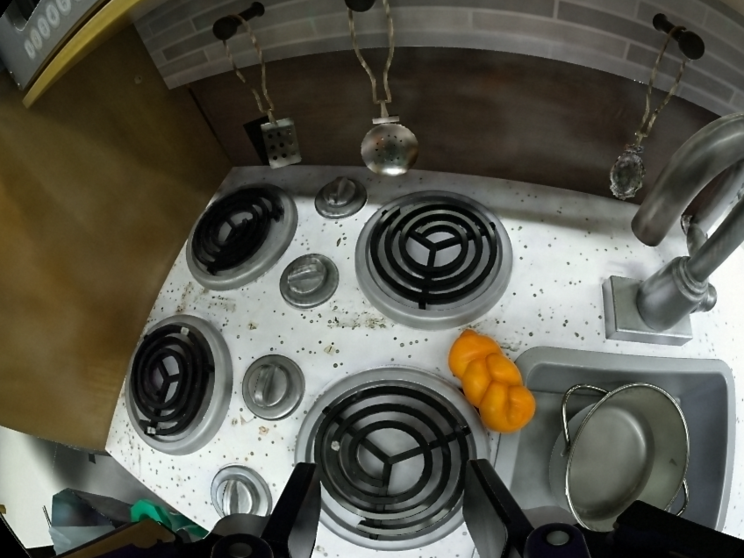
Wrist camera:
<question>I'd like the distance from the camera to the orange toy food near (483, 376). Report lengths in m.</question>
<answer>Approximately 0.186 m</answer>
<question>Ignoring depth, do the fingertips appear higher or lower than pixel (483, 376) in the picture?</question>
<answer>Lower</answer>
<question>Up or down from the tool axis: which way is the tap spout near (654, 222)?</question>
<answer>Up</answer>
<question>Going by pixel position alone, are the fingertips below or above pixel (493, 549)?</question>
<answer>Above</answer>
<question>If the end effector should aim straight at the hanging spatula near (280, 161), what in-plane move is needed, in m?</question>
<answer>Left: 0.091 m / up: 0.177 m</answer>
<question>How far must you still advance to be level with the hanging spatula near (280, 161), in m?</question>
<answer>Approximately 0.155 m</answer>
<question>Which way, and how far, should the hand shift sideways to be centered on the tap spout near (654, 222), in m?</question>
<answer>Right: 0.117 m</answer>
